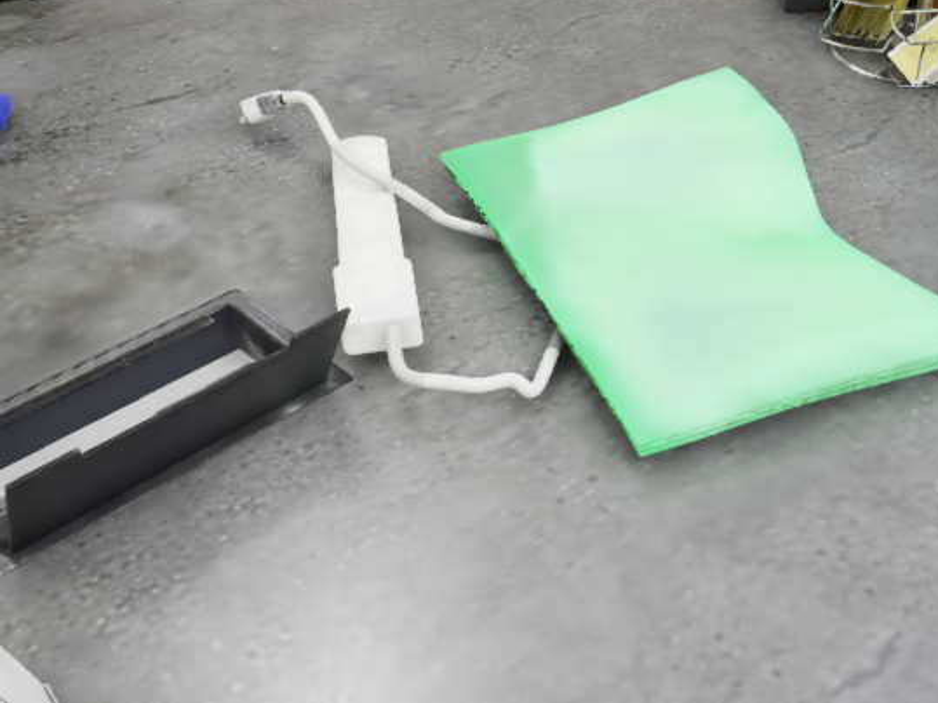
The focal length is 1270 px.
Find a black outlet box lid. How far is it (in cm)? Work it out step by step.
Position in the image: (199, 413)
Edge pixels: (7, 520), (342, 335)
Span in pixels = √((342 − 7)² + (520 − 335)²) = 383 px
True span ≈ 20.0 cm
Distance from the camera = focal length × true span / span in pixels = 1270 × 20.0 / 383 = 66.3 cm
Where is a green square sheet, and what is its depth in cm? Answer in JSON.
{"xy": [735, 312], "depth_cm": 77.4}
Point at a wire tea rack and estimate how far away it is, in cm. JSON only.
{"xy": [923, 13], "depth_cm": 110.2}
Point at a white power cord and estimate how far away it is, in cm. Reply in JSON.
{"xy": [261, 113], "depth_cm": 99.1}
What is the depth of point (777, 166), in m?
0.903
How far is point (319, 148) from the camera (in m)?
1.006
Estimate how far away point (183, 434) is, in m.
0.688
